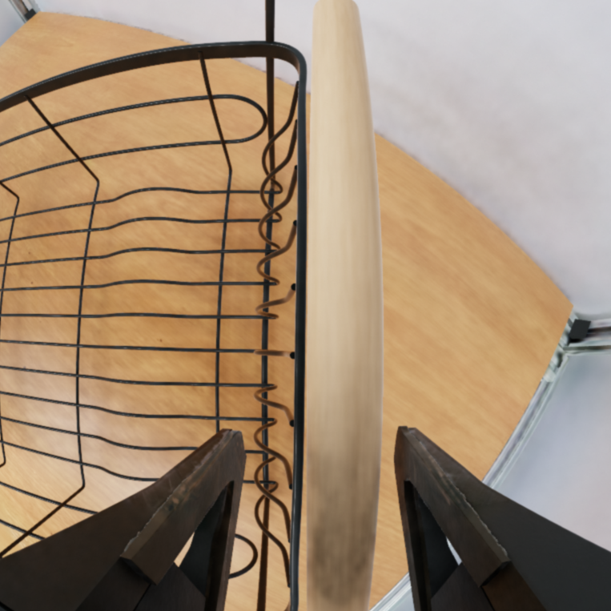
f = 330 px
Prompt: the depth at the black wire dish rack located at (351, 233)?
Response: Roughly 76 mm

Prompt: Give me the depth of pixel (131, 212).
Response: Roughly 284 mm

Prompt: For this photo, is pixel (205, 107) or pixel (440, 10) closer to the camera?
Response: Pixel (440, 10)

